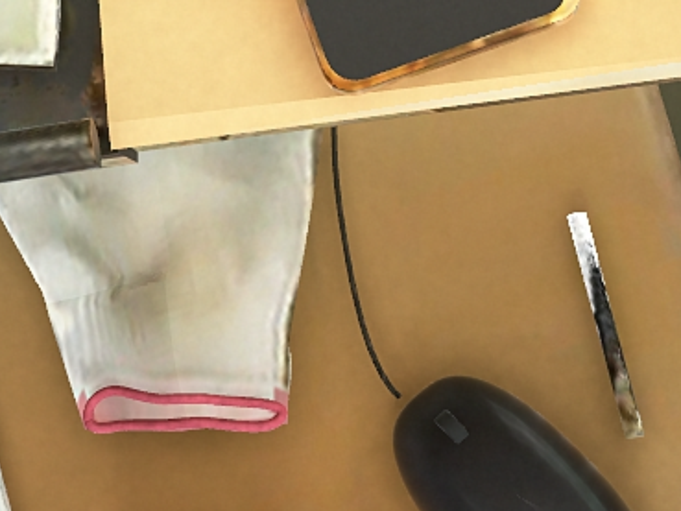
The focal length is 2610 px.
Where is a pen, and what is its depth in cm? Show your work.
Position in the image: (582, 235)
Edges: (576, 212), (635, 437)
Size in pixels = √((635 - 576)² + (437 - 212)²) = 233 px
Physical size ≈ 8.7 cm
Depth = focal length × physical size / size in pixels = 2610 × 8.7 / 233 = 97.5 cm
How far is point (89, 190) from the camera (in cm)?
95.6
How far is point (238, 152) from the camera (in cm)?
95.8
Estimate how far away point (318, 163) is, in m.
0.964
